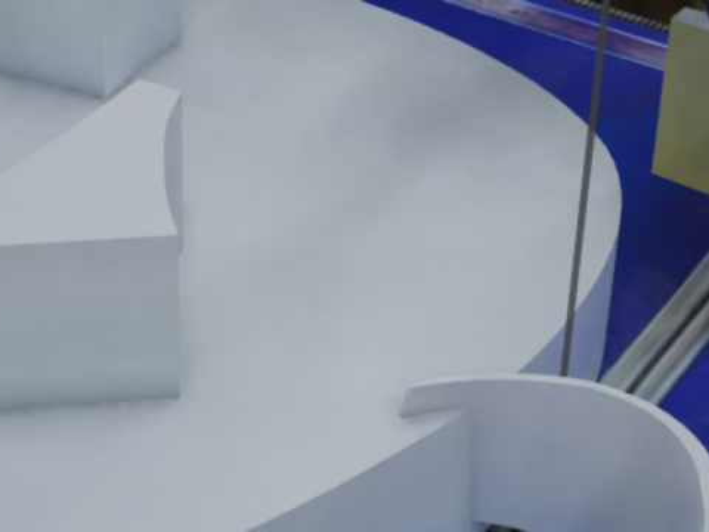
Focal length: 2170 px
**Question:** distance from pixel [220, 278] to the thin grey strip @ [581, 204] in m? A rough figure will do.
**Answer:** 0.2 m

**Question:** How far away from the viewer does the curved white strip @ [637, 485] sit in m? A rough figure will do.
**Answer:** 1.2 m

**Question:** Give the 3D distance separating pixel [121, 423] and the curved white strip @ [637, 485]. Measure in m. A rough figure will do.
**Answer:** 0.3 m

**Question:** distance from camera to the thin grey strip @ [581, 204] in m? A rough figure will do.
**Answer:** 1.2 m

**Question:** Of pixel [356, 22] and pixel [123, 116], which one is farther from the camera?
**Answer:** Pixel [356, 22]

